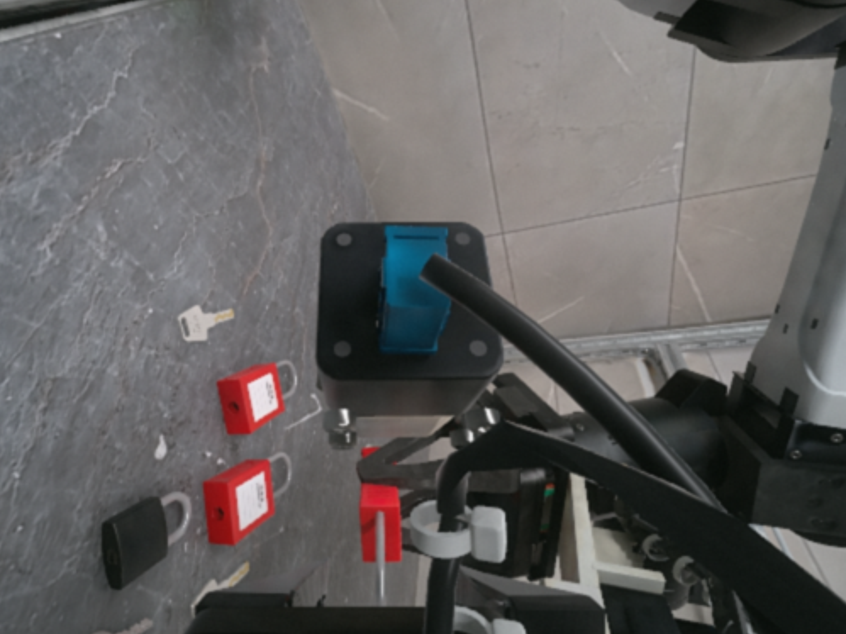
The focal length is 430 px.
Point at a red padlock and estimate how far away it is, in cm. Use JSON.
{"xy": [248, 405], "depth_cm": 28.9}
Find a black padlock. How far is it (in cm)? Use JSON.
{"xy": [124, 536], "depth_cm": 20.5}
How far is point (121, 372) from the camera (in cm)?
22.9
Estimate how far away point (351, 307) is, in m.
0.074
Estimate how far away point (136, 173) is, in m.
0.255
